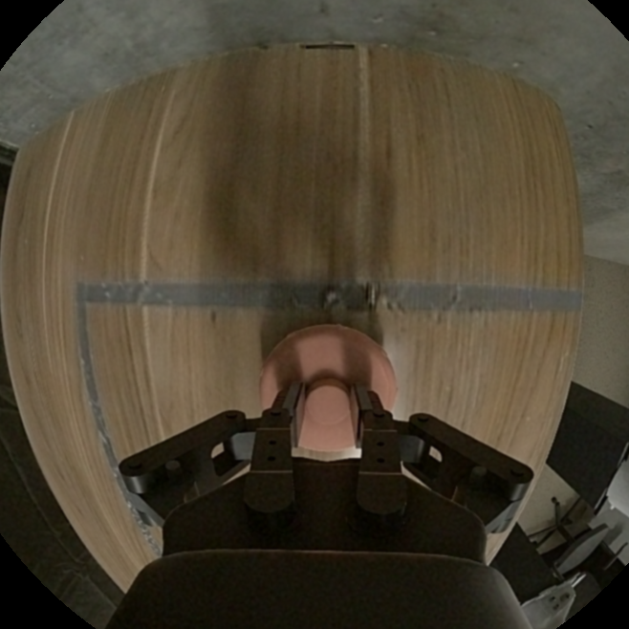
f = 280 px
(1) What's the as-the-crow-flies distance from the surface at (171,40) to the surface at (390,437) (centimetres)? Roughly is fine. Say it as you would aloud.
Solution: thirty-four centimetres
(2) between the surface at (95,499) and the surface at (341,194) which is further from camera
Solution: the surface at (95,499)
(3) Which is nearer in depth, the surface at (390,437) or the surface at (171,40)?
Solution: the surface at (390,437)
(4) How far off is the surface at (430,166) from whoever took this picture (centimetres)? Roughly is fine. Say it as you would aloud.
Solution: seventeen centimetres
